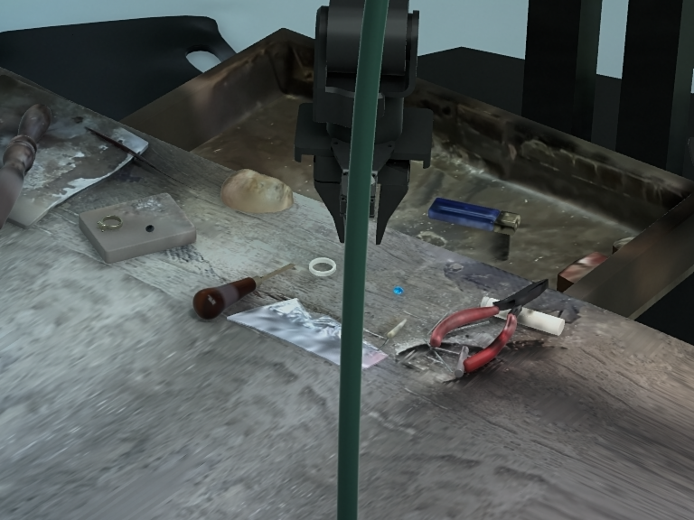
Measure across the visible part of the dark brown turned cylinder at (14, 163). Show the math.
Real span ≈ 2.4 cm
Endpoints: (2, 158), (29, 170)
Span in pixels = √((29 − 2)² + (170 − 158)²) = 30 px
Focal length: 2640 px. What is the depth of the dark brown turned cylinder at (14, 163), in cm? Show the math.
Distance from the camera = focal length × real span ÷ span in pixels = 2640 × 2.4 ÷ 30 = 211.2 cm
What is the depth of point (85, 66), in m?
3.32
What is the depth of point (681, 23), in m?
2.40
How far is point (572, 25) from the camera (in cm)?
243.2
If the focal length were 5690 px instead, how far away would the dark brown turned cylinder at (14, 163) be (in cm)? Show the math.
Distance from the camera = focal length × real span ÷ span in pixels = 5690 × 2.4 ÷ 30 = 455.2 cm
